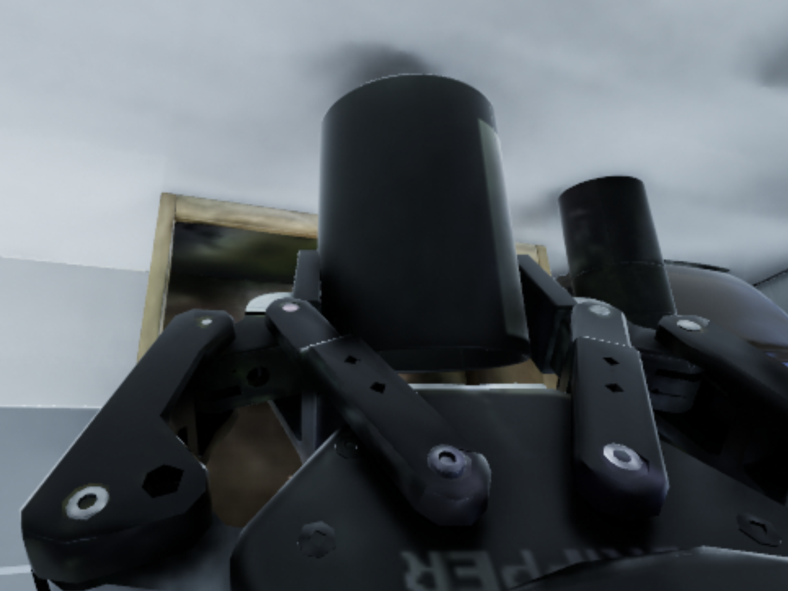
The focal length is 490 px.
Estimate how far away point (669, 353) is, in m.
0.115
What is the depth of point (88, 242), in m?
0.337
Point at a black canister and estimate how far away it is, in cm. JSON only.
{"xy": [455, 255], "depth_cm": 12.9}
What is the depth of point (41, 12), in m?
0.152
